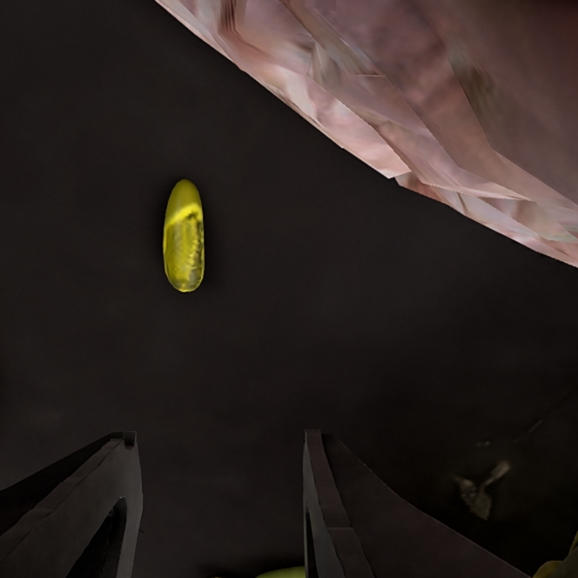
Operator: Depth estimate for the point at (76, 77), please. Write numbers in words.
Robot: Sixteen centimetres.
Operator: The point at (147, 450) — depth? Write numbers in words.
Robot: Twenty-one centimetres.
Operator: When you look at this picture and think about how far things are from the camera, which would you say is nearer, the point at (360, 92) or the point at (48, 282)?
Robot: The point at (360, 92).
Operator: How far back from the lens is the point at (294, 339)? Write numbers in words.
Robot: Twenty centimetres.
Operator: Between the point at (517, 44) and the point at (270, 198), which is nearer the lens?
Robot: The point at (517, 44).
Operator: How far from the point at (517, 44) is the point at (48, 282)? Write numbers in words.
Robot: Seventeen centimetres.
Operator: how far is it the point at (294, 339) to the point at (76, 77)
Write numbers in words.
Robot: Ten centimetres.
